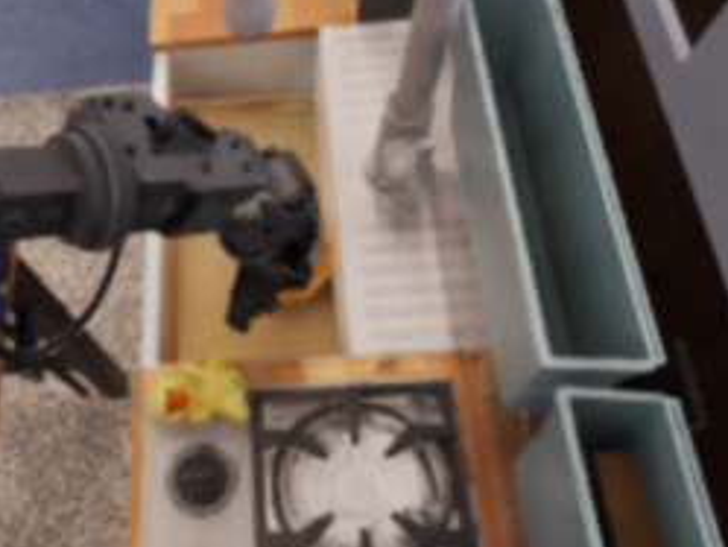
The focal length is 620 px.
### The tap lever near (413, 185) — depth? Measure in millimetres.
~461 millimetres

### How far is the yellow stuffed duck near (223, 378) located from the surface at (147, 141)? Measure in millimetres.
~207 millimetres

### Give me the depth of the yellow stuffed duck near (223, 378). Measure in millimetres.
~403 millimetres

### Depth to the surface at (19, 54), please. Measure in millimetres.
~1068 millimetres

